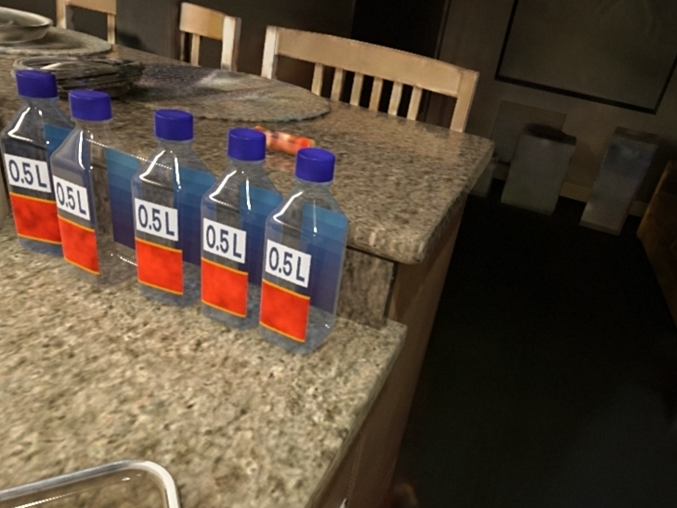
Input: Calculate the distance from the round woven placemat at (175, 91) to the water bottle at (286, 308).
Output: about 486 millimetres
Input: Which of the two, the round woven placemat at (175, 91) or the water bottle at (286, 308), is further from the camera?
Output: the round woven placemat
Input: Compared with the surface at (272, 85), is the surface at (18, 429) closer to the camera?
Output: yes
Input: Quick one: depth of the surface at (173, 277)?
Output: about 466 millimetres
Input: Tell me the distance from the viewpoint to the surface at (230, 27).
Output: about 1073 millimetres
